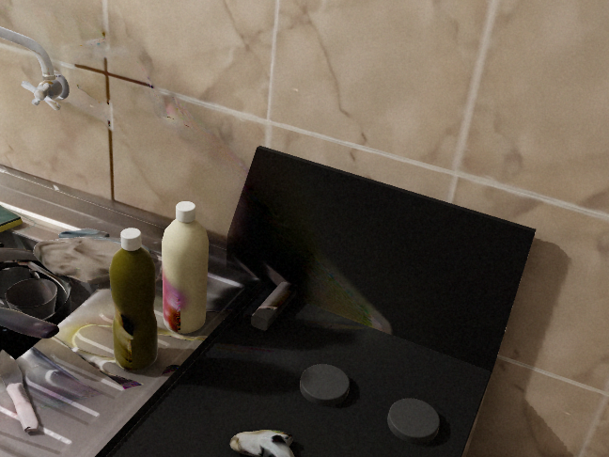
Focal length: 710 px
* **greater camera distance (the olive green detergent bottle located at x=130, y=326, the grey rag located at x=59, y=257):** The grey rag.
* **distance camera to the spot at x=114, y=263:** 110.3 cm.
* **point-to-point distance the grey rag located at x=59, y=257–the cream bottle located at x=181, y=279:** 29.7 cm.
